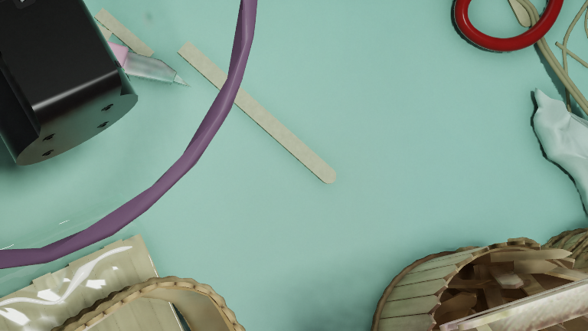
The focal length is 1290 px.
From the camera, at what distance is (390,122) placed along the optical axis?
2.531 ft

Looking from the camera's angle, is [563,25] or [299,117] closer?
[299,117]

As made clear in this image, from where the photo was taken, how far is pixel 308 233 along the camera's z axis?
2.455 feet

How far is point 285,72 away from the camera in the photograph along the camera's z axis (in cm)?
76.0

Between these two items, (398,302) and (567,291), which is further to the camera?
(398,302)

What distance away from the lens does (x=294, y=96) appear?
759 mm

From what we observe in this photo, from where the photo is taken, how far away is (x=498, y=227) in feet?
2.554

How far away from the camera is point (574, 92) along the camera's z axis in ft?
2.569

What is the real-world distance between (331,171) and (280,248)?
0.055 metres

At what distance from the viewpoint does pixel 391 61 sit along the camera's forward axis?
0.777 m

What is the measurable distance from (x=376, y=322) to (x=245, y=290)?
0.257 ft

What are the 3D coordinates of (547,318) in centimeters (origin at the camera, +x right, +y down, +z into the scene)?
(8.5, 5.1, 43.0)

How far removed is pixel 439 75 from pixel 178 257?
0.641ft

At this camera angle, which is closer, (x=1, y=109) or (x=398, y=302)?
(x=1, y=109)

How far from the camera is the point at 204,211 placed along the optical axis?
735 mm

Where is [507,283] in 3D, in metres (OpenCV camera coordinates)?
(0.106, 0.058, 0.636)

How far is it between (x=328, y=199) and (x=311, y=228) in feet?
0.066
